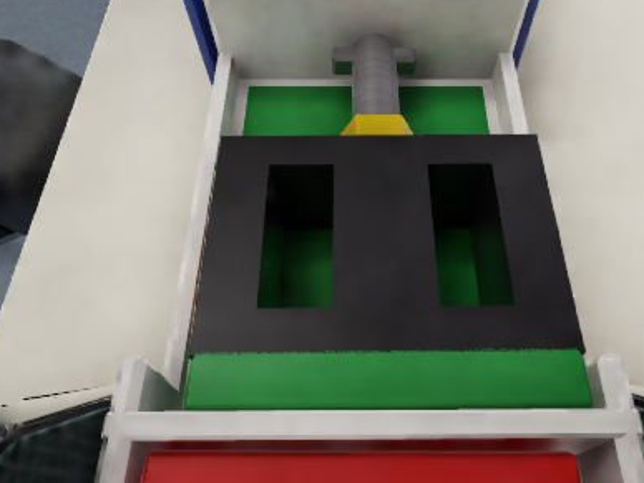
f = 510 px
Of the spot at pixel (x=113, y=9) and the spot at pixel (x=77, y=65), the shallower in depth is the spot at pixel (x=113, y=9).
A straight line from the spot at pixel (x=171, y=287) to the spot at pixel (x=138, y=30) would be 7 cm long.
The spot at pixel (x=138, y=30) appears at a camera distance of 13 cm.
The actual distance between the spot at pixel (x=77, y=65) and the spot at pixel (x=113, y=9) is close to 144 cm.
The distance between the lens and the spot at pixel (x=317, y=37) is 10 cm.
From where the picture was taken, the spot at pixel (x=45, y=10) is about 152 cm away.
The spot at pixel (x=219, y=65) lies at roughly 10 cm from the camera.
